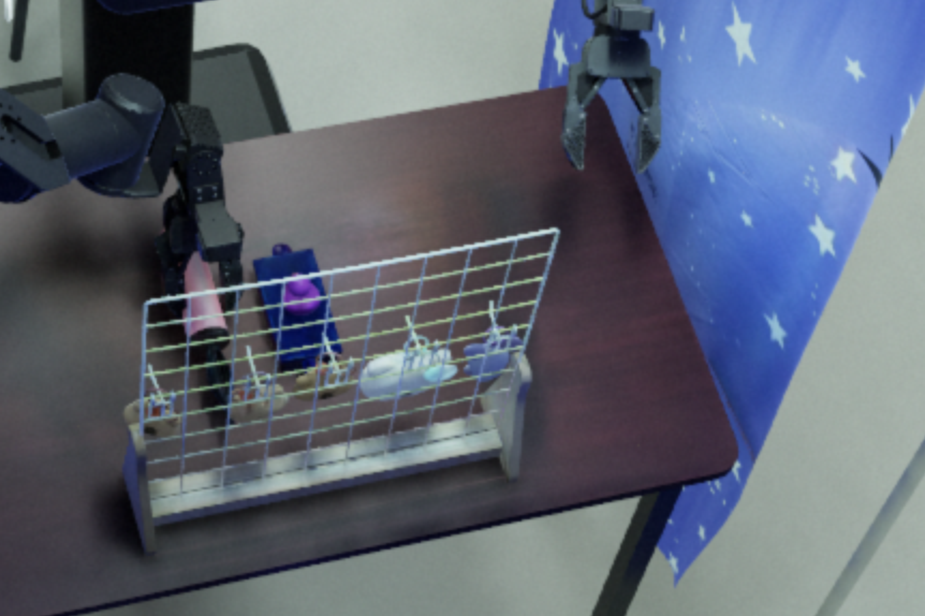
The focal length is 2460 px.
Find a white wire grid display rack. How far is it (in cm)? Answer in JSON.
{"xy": [389, 456], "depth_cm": 295.4}
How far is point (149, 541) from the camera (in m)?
2.865
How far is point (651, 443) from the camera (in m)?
3.037
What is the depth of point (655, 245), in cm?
317.1
